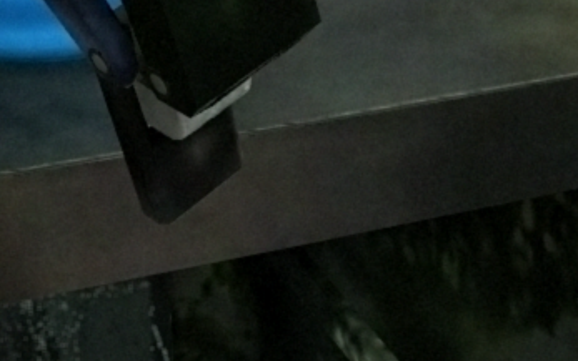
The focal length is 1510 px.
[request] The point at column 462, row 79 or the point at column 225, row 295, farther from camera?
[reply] the point at column 225, row 295
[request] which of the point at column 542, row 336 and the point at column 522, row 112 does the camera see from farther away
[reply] the point at column 542, row 336
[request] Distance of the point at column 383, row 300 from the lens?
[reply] 88.7 centimeters
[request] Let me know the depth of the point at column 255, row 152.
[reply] 40.7 centimeters
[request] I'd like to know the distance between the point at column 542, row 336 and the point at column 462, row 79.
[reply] 29.9 centimeters
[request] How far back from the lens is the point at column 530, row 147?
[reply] 44.5 centimeters
